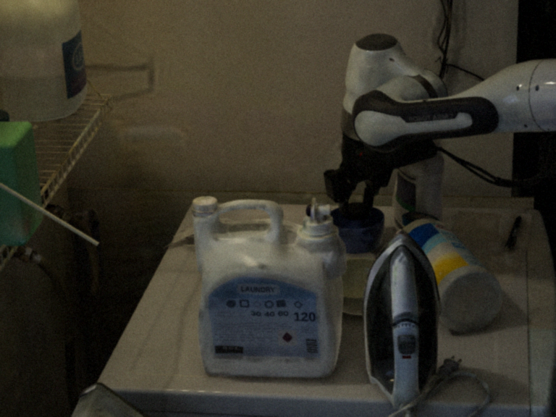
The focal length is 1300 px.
Looking at the large white jug seen at (285, 293) and the spot at pixel (92, 326), what sits nearer the lens is the large white jug seen at (285, 293).
The iron power cord seen at (469, 374) has a depth from the camera of 1.93 m.
Comparing the spot at pixel (310, 199) and the spot at pixel (314, 389), the smaller distance from the camera belongs to the spot at pixel (314, 389).
From the look of it, the spot at pixel (344, 330) is 2.08 m from the camera.
distance from the iron power cord seen at (469, 374) to the large white jug seen at (285, 293) is roughly 0.30 m
Measured in 3D, the distance from the spot at pixel (314, 389) to the spot at pixel (237, 402) is 0.12 m.
